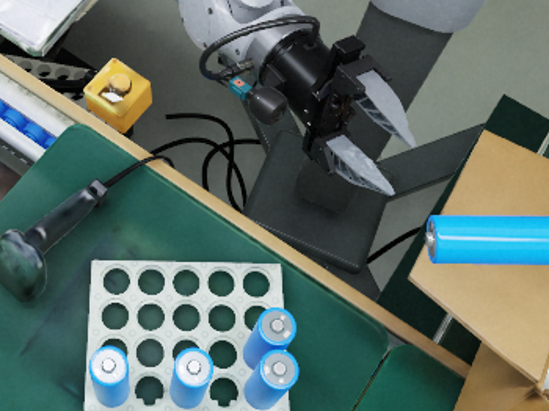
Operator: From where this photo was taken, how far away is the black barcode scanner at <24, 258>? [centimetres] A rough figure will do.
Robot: Around 91 cm
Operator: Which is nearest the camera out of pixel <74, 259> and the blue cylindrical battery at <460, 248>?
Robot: The blue cylindrical battery at <460, 248>
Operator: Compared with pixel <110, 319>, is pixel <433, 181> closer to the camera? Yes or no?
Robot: No
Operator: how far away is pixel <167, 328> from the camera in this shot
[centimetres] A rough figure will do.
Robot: Around 96 cm
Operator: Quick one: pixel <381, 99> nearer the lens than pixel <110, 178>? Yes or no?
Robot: Yes
